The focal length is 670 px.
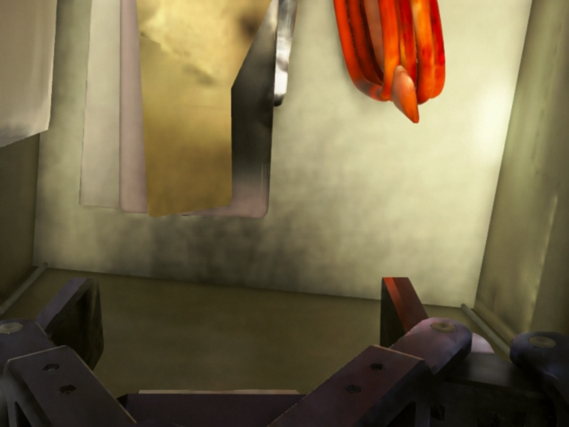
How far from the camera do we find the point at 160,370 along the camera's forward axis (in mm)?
338

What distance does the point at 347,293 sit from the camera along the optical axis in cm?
49.6

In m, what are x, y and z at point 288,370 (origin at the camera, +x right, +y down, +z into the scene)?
(0.002, 0.083, 0.358)

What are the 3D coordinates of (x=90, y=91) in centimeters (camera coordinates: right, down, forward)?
(-11.2, -7.0, 39.0)

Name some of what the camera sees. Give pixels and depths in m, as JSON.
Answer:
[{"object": "gold rectangular packet", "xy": [210, 39], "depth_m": 0.340}]

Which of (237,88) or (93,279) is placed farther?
(237,88)

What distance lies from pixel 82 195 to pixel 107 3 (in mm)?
112

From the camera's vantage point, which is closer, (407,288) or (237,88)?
(407,288)

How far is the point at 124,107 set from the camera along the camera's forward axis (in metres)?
0.354

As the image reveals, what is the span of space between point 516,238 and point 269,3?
0.750 ft

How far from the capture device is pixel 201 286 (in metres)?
0.477

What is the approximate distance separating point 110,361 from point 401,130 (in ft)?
0.833

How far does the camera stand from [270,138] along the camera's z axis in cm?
36.6

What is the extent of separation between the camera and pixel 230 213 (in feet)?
1.215

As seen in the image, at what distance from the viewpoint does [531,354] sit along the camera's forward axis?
129mm

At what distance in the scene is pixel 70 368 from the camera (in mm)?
116

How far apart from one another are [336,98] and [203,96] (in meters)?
0.145

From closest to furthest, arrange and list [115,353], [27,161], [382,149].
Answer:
1. [115,353]
2. [27,161]
3. [382,149]
